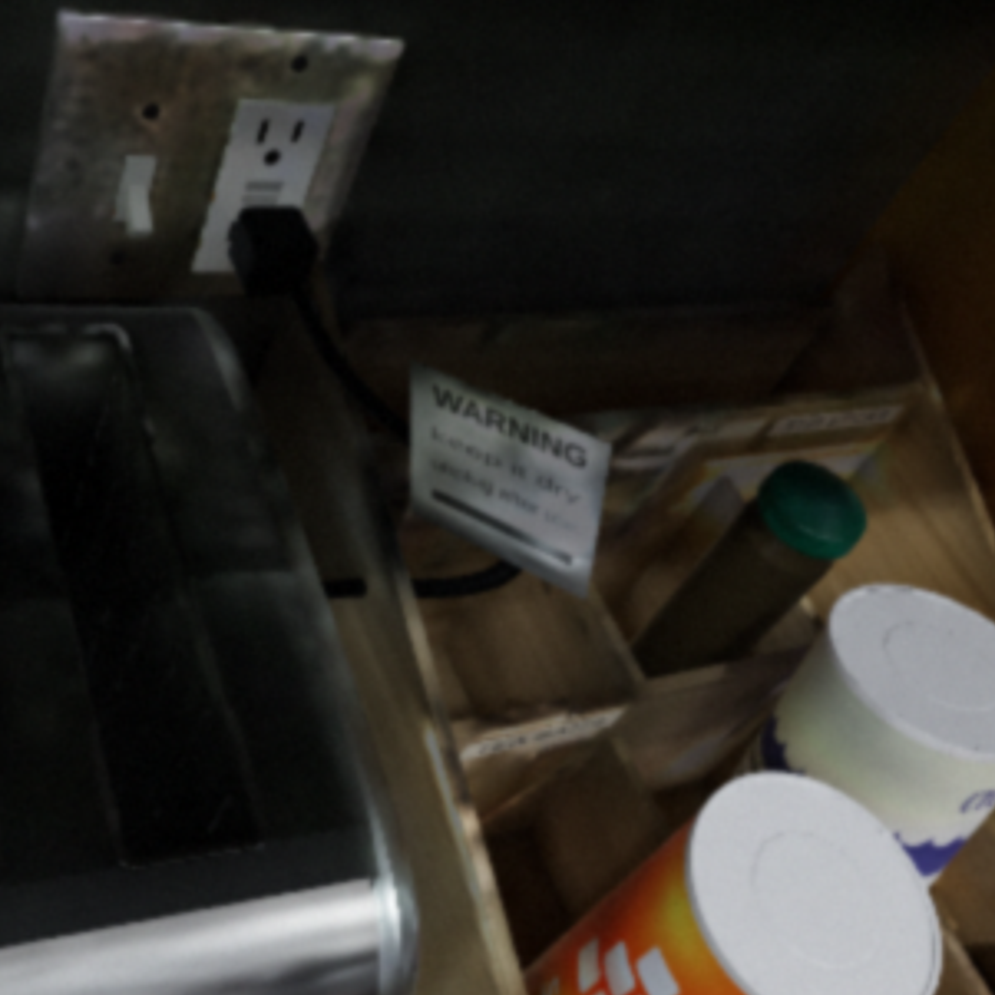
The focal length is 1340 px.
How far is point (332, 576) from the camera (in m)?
0.48
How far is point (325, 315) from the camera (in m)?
0.46
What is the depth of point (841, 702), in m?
0.42
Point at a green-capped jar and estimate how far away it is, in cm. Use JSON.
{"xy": [755, 580], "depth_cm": 48.2}
